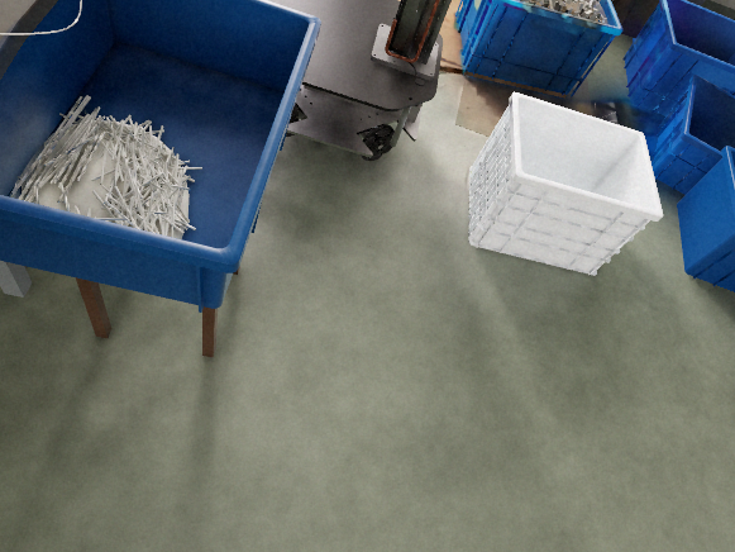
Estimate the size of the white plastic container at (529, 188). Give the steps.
Actual size: about 59.6 cm
Opposite edges: (474, 162), (657, 220)
Size in pixels = sqrt((657 - 474)^2 + (220 - 162)^2) = 192 px
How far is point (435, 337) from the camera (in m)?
1.552
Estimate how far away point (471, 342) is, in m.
1.578
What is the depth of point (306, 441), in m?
1.297
